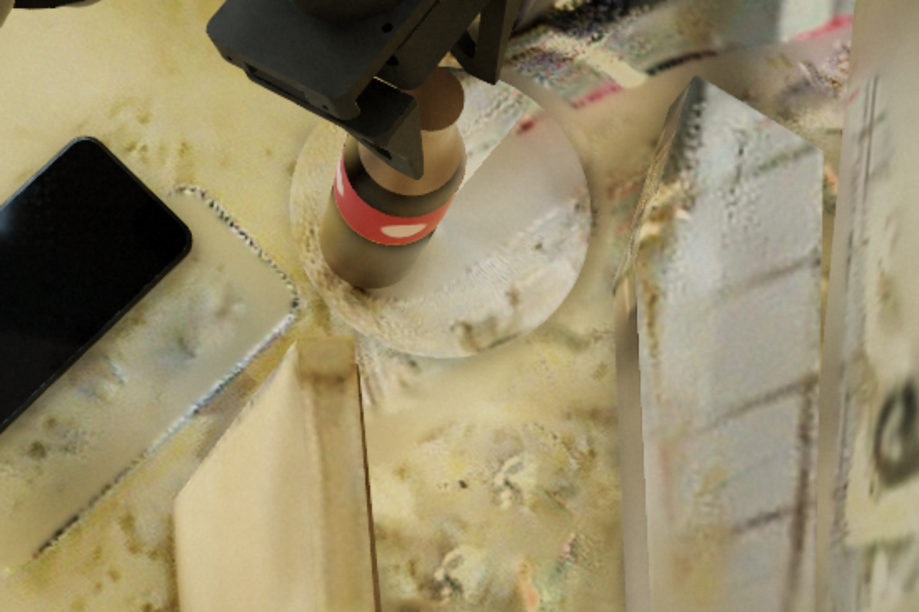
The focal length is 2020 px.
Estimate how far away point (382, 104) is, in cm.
68.1
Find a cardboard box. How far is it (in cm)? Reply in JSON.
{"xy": [254, 512], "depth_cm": 81.8}
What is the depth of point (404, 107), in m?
0.677
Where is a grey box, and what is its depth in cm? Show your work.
Position in the image: (691, 556)
Edges: (615, 358), (820, 362)
Span in pixels = √((820 - 615)² + (362 - 358)²) = 205 px
Real span ≈ 9.5 cm
Distance from the camera = focal length · real span / span in pixels = 2020 · 9.5 / 205 = 93.6 cm
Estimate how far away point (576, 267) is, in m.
0.966
